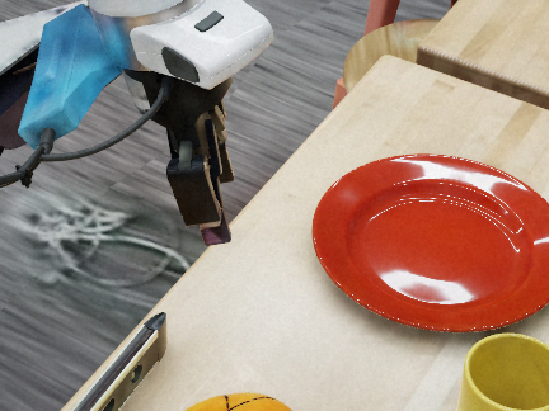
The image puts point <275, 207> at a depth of 1.33 m.
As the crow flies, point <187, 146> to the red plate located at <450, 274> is 0.43 m.
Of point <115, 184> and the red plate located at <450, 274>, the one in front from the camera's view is the red plate located at <450, 274>.
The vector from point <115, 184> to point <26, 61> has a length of 1.14 m.
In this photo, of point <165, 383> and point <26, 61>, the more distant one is point <26, 61>.
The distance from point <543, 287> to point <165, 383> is 0.38 m.
